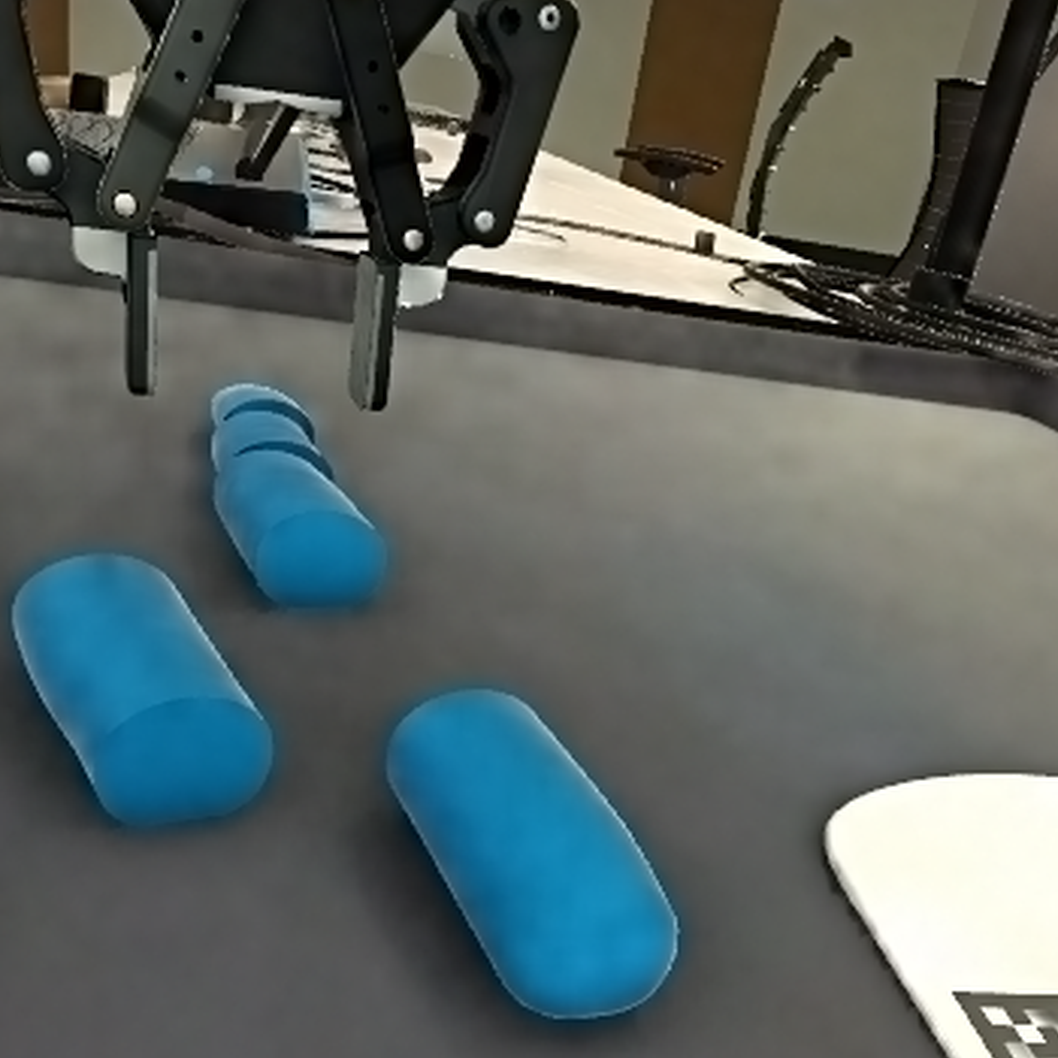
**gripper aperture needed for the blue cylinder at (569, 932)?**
27 mm

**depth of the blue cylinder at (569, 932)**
159 mm

